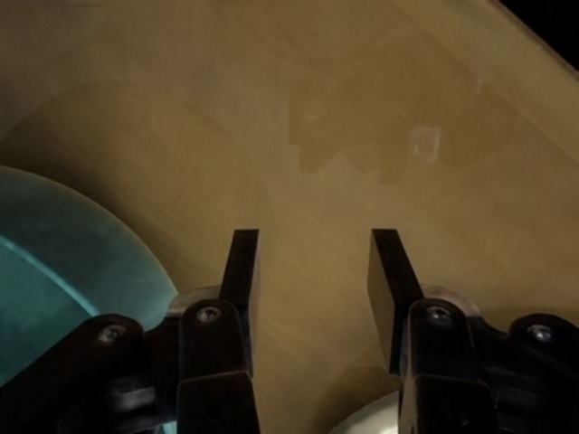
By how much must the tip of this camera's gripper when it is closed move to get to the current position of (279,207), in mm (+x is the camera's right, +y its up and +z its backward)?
(-11, 15, -47)

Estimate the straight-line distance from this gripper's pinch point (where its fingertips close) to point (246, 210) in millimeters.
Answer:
58

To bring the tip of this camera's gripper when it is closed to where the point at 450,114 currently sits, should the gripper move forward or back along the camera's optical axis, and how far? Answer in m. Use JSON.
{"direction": "forward", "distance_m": 0.019}

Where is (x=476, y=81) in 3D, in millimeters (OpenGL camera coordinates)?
(60, 43, -161)

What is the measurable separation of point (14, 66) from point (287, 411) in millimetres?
191

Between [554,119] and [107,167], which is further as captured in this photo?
[107,167]

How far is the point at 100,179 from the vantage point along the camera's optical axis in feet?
0.679

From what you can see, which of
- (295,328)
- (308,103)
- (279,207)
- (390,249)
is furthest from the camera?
(295,328)

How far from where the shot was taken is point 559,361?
0.297 feet

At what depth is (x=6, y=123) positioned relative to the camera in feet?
0.671

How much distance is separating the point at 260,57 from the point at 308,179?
1.85 inches

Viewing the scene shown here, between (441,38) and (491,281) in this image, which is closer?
(441,38)

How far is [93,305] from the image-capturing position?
0.460 feet

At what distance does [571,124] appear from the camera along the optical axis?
16.1 cm

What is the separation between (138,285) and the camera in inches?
6.42

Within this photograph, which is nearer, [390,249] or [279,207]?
[390,249]

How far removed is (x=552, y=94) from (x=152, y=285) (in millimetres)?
144

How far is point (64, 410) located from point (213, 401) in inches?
1.08

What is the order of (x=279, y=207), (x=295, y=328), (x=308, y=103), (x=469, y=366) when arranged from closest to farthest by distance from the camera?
(x=469, y=366) < (x=308, y=103) < (x=279, y=207) < (x=295, y=328)

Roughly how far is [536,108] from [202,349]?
132 mm

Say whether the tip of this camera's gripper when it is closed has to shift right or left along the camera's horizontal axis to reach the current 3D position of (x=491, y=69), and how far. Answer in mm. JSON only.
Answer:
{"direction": "right", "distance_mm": 57}

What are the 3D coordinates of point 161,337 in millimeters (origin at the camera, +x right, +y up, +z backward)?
(-27, -25, -105)

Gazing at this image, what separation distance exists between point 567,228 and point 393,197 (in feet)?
0.200

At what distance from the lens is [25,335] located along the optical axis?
0.251 metres

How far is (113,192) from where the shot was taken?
20.8 cm

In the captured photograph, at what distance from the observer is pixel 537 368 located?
0.307ft

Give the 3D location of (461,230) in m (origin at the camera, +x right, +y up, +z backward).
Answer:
(0.063, -0.005, -0.184)
